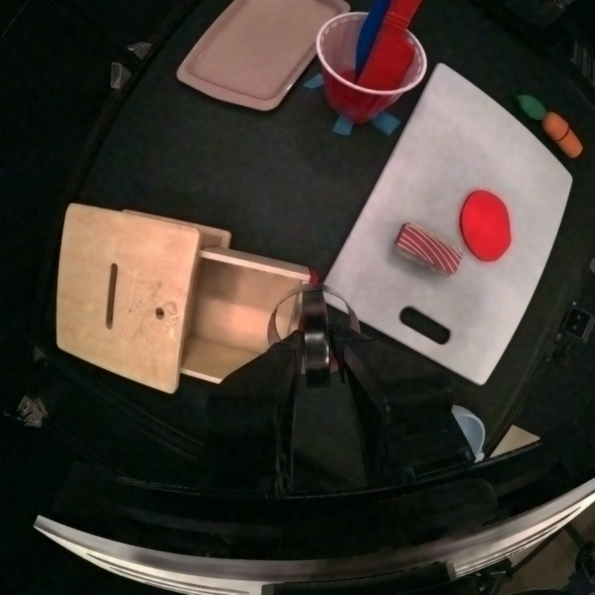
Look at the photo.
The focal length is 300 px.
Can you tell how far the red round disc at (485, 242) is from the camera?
It's 30.6 centimeters away.
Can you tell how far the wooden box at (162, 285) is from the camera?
It's 22.5 centimeters away.
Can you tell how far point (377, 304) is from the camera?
It's 33.1 centimeters away.
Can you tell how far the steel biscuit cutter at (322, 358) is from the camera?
It's 13.6 centimeters away.
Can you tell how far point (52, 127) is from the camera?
It's 22.2 centimeters away.
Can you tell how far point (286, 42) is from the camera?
It's 27.6 centimeters away.
